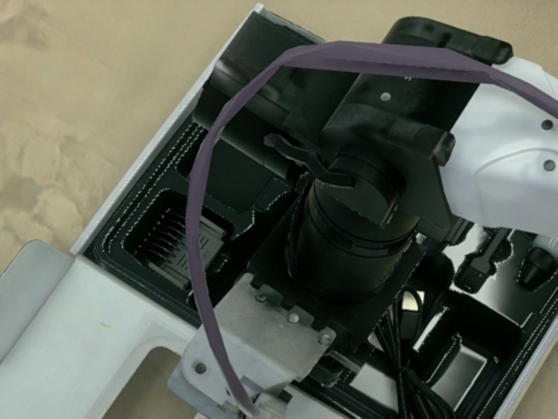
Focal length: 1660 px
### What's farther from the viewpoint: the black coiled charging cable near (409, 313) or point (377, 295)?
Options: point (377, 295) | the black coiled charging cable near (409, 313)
the black coiled charging cable near (409, 313)

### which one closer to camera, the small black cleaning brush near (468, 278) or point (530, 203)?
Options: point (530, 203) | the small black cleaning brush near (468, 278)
point (530, 203)

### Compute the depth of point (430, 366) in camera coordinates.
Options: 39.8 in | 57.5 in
39.8 in

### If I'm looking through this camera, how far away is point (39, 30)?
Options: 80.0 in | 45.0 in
45.0 in

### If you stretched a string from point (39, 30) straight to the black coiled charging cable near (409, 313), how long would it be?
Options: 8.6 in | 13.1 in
13.1 in

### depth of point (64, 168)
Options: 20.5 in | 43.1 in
43.1 in

